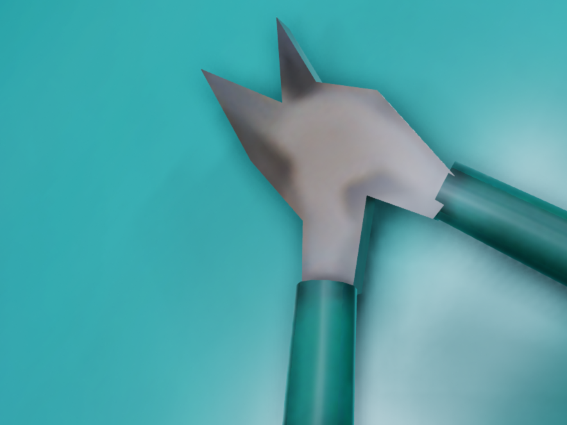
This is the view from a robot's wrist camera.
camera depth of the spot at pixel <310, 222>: 133 millimeters
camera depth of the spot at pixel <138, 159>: 165 millimeters
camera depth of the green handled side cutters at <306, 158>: 135 millimeters
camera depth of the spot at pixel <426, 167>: 130 millimeters
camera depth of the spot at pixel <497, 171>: 150 millimeters
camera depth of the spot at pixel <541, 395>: 140 millimeters
